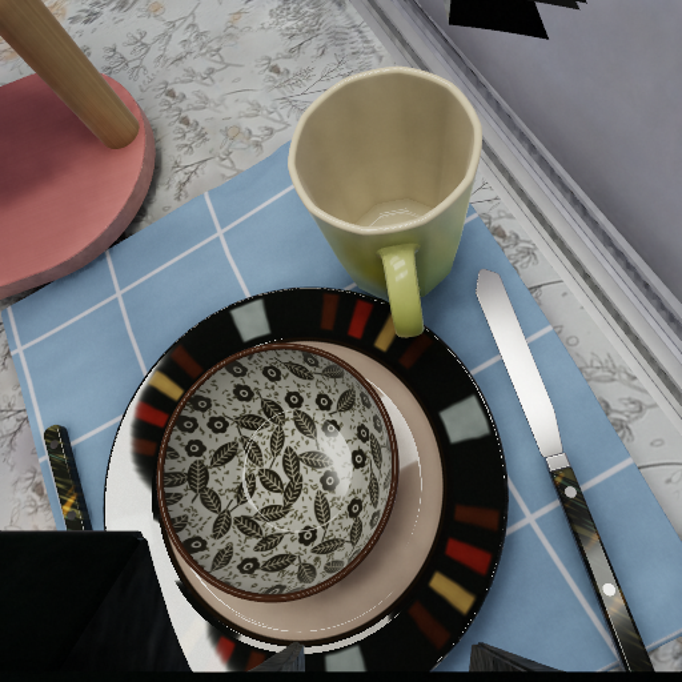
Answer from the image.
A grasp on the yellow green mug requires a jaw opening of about 81 mm.
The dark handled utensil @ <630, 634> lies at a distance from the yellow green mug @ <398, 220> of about 248 mm.
